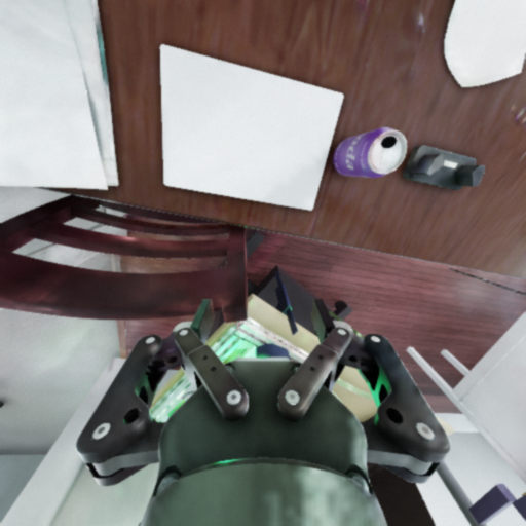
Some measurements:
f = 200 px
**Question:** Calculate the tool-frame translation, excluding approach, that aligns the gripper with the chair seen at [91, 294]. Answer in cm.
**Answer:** left 25.5cm, down 5.5cm

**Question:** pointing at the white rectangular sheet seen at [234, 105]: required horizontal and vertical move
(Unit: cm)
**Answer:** left 4.8cm, up 21.8cm

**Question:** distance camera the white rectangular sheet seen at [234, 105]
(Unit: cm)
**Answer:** about 33.4cm

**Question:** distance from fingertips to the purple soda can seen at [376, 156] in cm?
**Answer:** about 26.7cm

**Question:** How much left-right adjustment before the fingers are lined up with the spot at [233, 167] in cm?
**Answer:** left 5.5cm

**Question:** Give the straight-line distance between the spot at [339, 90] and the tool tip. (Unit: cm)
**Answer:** about 39.3cm

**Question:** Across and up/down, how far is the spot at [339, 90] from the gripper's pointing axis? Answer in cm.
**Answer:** right 13.3cm, up 24.5cm

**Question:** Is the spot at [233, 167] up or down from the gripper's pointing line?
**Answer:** up

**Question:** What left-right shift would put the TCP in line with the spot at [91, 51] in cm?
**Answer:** left 24.8cm

